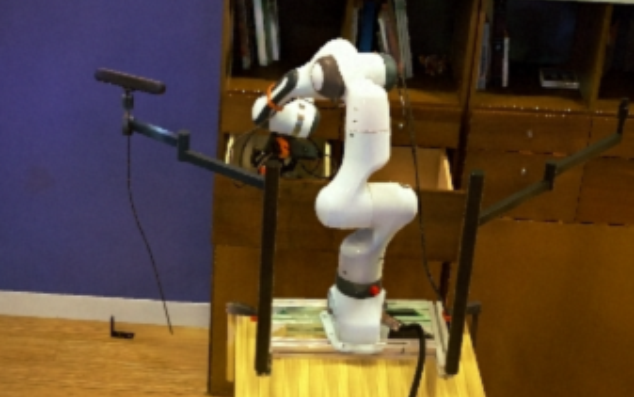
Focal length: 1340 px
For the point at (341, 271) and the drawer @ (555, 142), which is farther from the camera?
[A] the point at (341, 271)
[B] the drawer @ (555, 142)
B
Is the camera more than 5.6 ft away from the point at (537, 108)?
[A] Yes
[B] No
A
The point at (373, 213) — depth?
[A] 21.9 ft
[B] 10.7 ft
B
